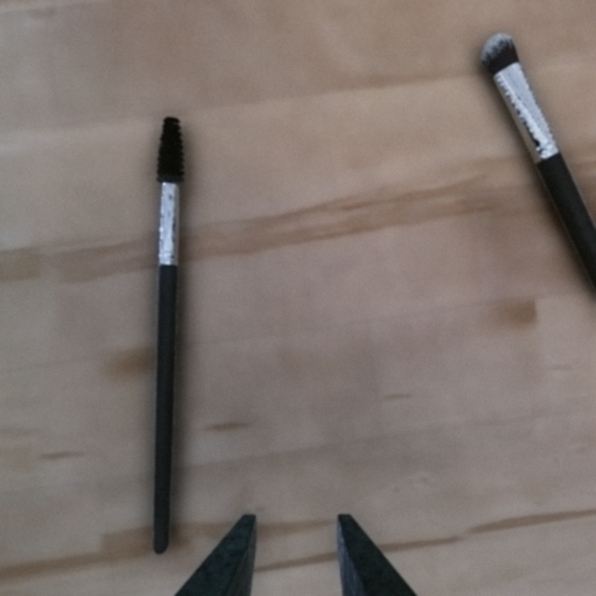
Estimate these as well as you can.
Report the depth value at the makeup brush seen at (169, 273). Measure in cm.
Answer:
Roughly 10.4cm.
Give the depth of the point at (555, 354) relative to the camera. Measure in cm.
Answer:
Roughly 11.4cm.
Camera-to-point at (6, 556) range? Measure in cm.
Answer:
Roughly 11.0cm.
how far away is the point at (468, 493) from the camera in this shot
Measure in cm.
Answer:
Roughly 11.4cm.
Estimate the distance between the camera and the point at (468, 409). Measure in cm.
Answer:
Roughly 11.4cm.
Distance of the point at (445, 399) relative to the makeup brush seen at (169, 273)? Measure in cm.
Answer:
Roughly 11.2cm.
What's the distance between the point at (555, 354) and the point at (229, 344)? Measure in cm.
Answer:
Roughly 12.5cm.
